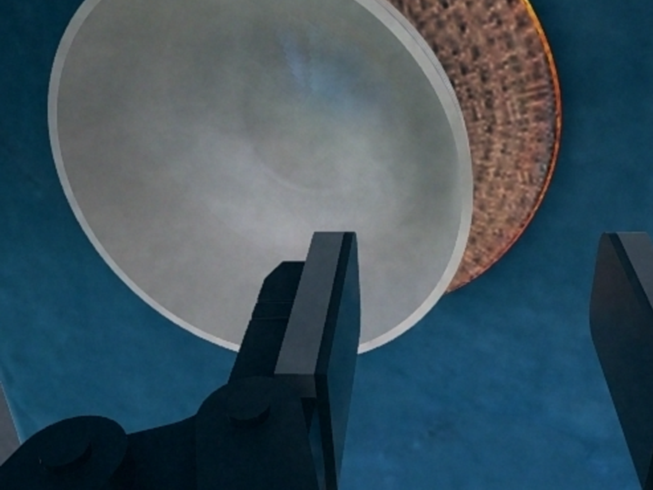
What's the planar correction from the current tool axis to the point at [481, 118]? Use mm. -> Shift 9 millimetres right and 15 millimetres down.
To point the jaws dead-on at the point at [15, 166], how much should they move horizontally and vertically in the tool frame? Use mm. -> Shift 172 millimetres left and 53 millimetres down.
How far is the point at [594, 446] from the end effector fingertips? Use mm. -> Close to 190 millimetres.
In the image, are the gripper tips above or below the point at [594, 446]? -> The gripper tips appear above the point at [594, 446] in the image.
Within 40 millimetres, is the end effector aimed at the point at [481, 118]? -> yep
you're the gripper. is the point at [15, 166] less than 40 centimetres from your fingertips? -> yep
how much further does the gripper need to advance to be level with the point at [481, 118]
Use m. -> Approximately 0.113 metres.
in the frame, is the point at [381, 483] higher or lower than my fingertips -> The point at [381, 483] is lower in the frame.
